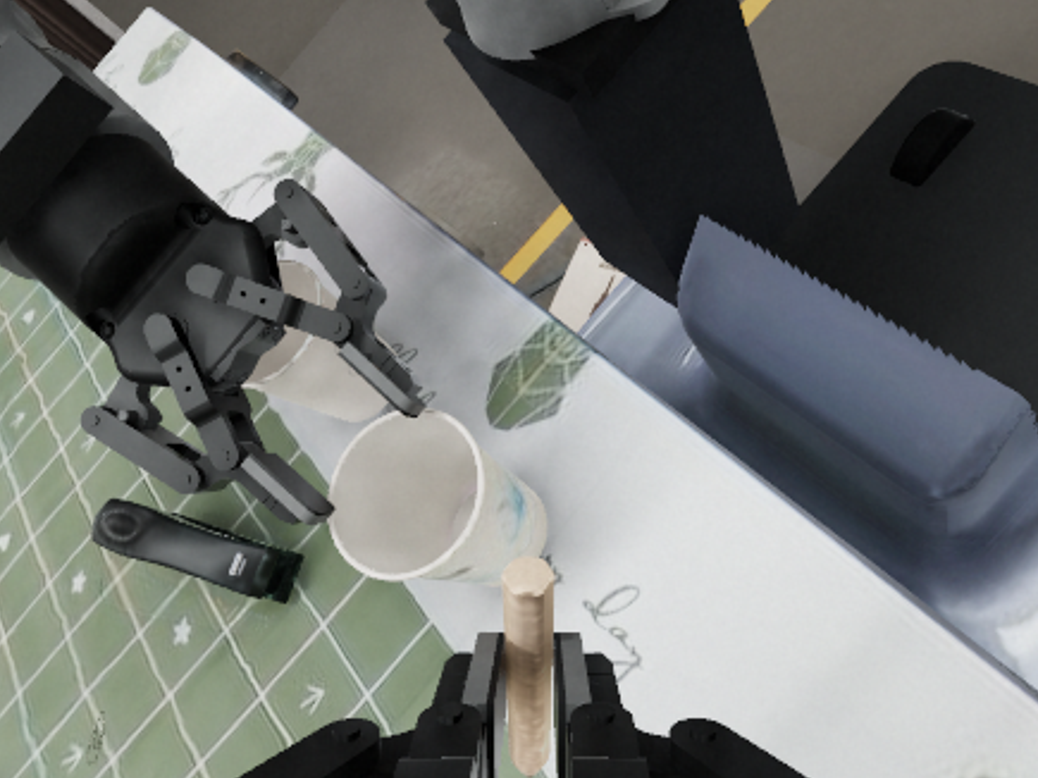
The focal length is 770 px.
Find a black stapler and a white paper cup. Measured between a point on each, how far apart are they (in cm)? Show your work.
Black stapler: at (177, 552), depth: about 40.9 cm
White paper cup: at (404, 478), depth: about 36.1 cm
Offset across the image: about 13.6 cm
Depth offset = 40.9 - 36.1 = 4.8 cm
Straight-line distance = sqrt(offset across the image^2 + depth offset^2) = sqrt(13.6^2 + 4.8^2) = 14.4 cm
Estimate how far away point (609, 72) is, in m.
0.459
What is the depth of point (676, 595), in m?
0.331
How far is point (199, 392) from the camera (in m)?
0.309
